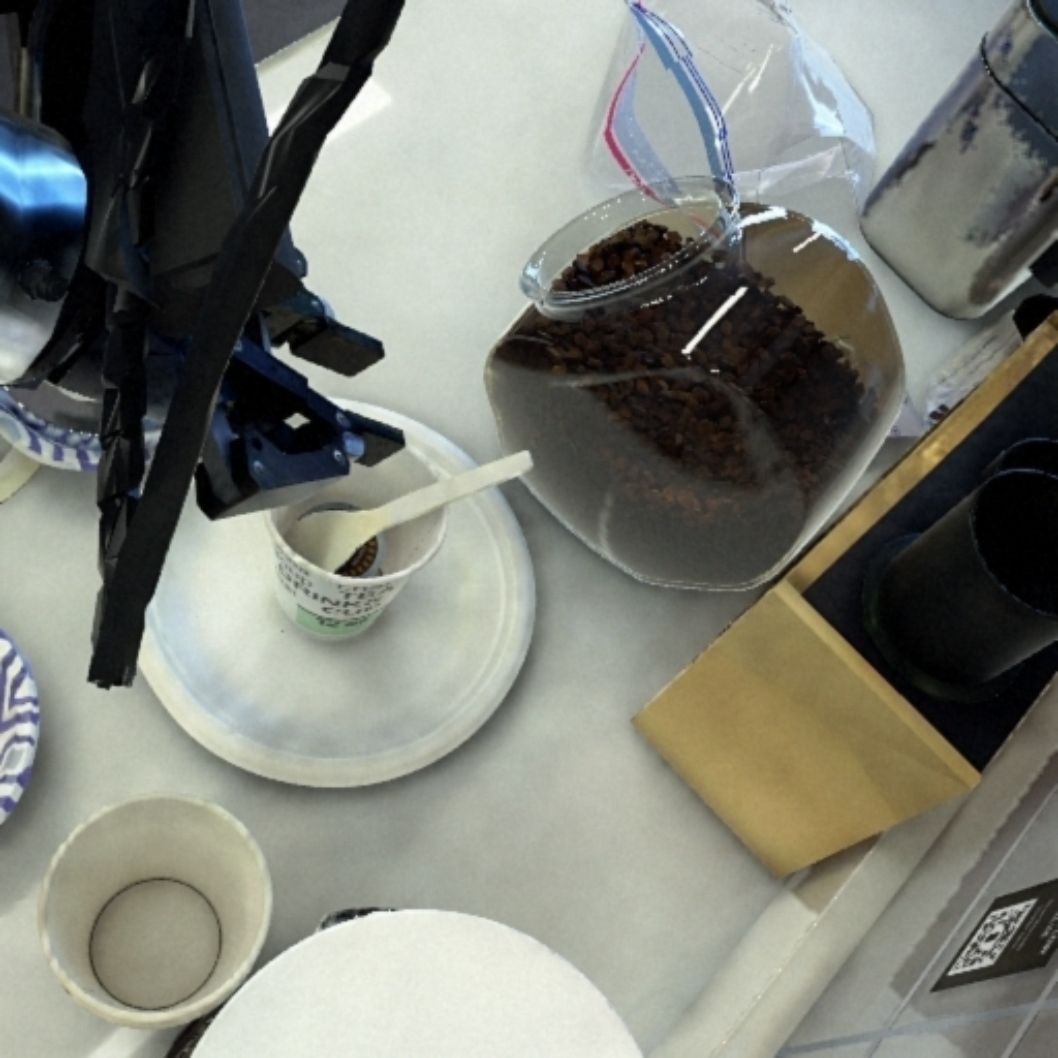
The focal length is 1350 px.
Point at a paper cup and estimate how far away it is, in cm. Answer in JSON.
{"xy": [135, 885], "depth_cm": 63.3}
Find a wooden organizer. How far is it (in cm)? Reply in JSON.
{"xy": [804, 699], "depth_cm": 62.5}
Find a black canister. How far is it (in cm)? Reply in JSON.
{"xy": [986, 592], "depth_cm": 53.3}
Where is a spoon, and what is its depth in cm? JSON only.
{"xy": [327, 552], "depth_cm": 69.4}
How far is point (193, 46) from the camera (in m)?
0.40
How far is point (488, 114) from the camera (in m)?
0.93
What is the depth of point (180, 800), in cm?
54.9
